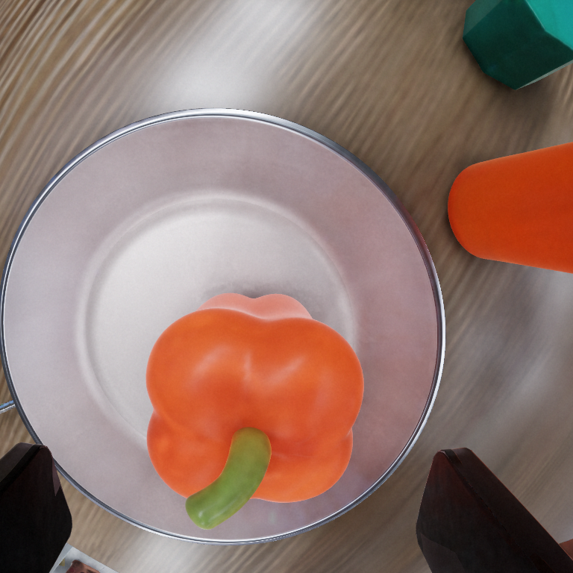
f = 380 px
[request] remaining gripper advance to the surface at (414, 315)? Reply in plain English.
[reply] The surface at (414, 315) is 1.7 in ahead.
[request] Work out how far left or right the surface at (414, 315) is from the claw. Reply in plain English.
[reply] Something like 1.9 in right.
[request] what correction lines the end effector up with the surface at (13, 17)? horizontal and vertical
Reply in plain English.
[reply] About 4.0 in left and 5.7 in up.
[request] The surface at (310, 262) — how much sideways and how much up or down to line up? Reply in plain English.
[reply] 0.8 in right and 1.5 in up to line up with the surface at (310, 262).
[request] So how far away from us is the surface at (13, 17) in this picture? Reply in plain English.
[reply] 4.3 in.
[request] I'm the arm. In my wrist camera, how far is the surface at (414, 315) above or below where I'm pointing? Reply in plain English.
[reply] Jog 0.9 in up.
